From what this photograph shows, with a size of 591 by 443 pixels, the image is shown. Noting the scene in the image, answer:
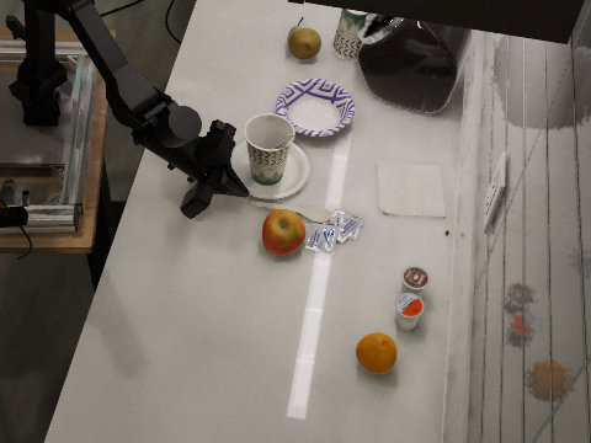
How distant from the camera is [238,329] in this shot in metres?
1.491

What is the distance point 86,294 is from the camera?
2.525m

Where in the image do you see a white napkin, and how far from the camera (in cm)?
(426, 190), 169.5 cm

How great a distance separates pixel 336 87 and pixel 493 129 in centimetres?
39.2

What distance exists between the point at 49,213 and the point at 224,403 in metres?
0.530

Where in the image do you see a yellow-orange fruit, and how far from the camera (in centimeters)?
(371,353), 142.0 centimeters

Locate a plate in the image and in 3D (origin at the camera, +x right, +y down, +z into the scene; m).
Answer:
(320, 107), at (0.050, -0.224, 1.807)

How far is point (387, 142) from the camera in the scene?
1764mm

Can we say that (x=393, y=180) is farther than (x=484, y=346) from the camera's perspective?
Yes

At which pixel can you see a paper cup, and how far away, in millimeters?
(270,124), 1646 millimeters

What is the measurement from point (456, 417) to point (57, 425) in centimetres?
58.7

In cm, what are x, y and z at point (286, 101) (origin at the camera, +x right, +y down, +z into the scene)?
(-1.8, -23.2, 177.7)

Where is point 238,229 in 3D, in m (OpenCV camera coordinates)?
(-0.100, 0.014, 1.613)

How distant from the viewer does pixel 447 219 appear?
1657mm

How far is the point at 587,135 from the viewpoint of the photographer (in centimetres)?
89.8

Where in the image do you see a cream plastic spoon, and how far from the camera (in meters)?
(321, 215), 1.641 meters

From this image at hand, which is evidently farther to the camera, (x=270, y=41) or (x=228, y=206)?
(x=270, y=41)

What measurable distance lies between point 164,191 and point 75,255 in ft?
3.386

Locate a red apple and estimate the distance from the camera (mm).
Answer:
[288,234], 1548 mm

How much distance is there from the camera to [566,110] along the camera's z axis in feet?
3.294

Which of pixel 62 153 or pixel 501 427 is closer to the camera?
pixel 501 427

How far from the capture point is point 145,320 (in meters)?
1.490

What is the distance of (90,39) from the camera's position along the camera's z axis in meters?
1.470
